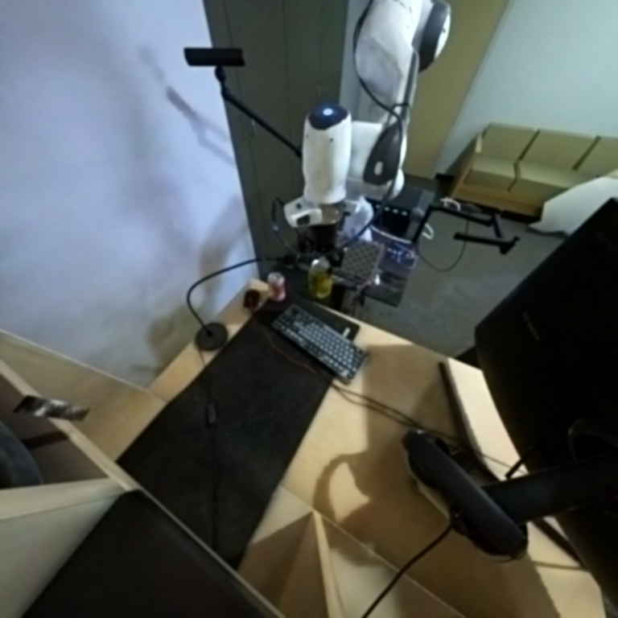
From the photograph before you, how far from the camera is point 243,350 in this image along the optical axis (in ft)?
2.465

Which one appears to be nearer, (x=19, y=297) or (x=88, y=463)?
(x=88, y=463)

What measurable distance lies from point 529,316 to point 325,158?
0.532m

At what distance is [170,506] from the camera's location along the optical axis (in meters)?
0.495

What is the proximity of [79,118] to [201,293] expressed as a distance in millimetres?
745

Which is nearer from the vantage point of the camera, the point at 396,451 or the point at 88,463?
the point at 88,463

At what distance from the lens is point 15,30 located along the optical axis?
1.419 ft

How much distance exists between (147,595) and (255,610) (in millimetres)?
65

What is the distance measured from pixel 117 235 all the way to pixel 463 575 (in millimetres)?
1336

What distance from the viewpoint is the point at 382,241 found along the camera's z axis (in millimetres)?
1172

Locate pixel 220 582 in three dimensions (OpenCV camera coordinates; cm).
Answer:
(-5.4, 16.8, 12.7)

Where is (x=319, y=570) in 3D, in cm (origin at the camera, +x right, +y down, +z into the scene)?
(1.2, 31.1, 24.5)

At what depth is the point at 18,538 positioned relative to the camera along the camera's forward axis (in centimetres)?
10.3

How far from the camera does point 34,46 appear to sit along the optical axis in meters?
0.457

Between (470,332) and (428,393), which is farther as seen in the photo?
(470,332)

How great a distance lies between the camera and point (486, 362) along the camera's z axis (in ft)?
1.864

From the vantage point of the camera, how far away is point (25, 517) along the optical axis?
0.337 feet
